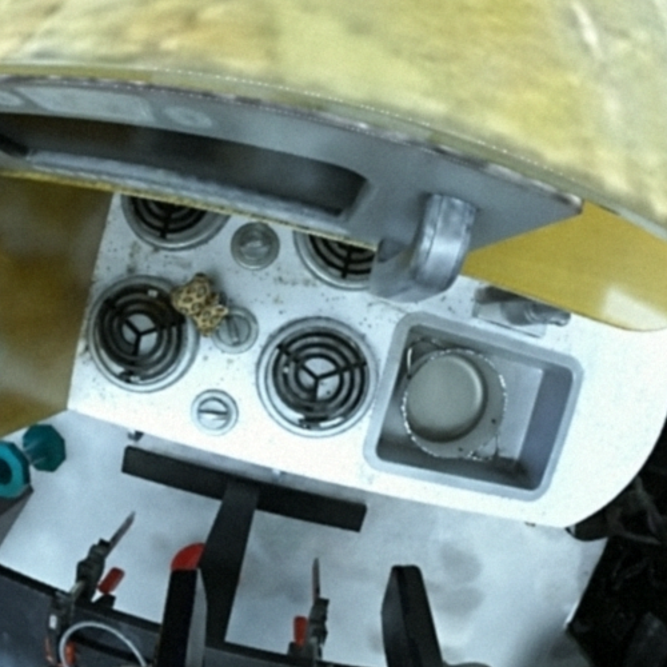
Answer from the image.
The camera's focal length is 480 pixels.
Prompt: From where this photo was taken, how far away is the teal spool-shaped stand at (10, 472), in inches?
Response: The depth is 35.5 inches.

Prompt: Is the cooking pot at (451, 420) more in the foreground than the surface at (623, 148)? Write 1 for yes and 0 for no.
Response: 0

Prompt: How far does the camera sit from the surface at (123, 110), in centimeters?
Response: Roughly 13.1 centimeters from the viewpoint.

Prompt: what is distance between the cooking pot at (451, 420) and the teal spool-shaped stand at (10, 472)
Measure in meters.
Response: Close to 0.962 meters.

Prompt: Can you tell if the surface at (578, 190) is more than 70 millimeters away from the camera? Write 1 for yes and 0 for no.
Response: 1

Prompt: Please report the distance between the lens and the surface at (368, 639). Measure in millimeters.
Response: I'd estimate 1144 millimeters.

